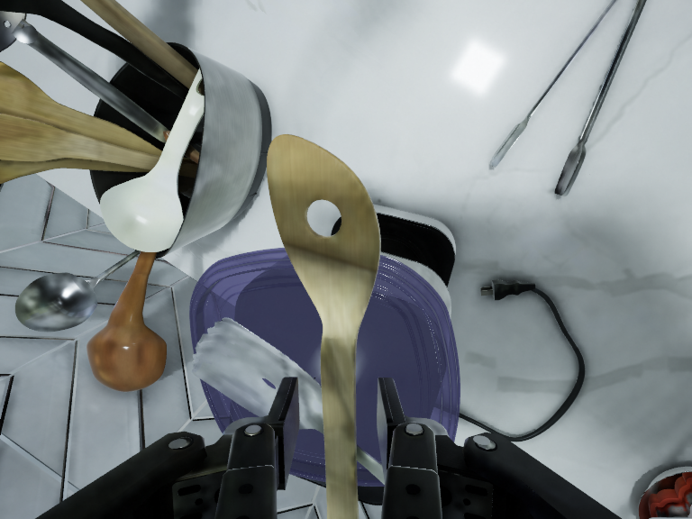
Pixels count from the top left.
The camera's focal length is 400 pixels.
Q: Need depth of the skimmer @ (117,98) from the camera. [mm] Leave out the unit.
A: 347
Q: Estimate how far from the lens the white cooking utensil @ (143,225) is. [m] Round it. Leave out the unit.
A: 0.42
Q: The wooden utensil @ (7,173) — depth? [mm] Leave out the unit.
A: 329
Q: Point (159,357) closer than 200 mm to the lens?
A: No.
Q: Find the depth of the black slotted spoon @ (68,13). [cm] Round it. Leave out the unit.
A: 27
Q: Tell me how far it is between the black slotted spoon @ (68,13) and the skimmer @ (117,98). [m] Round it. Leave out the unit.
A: 0.08
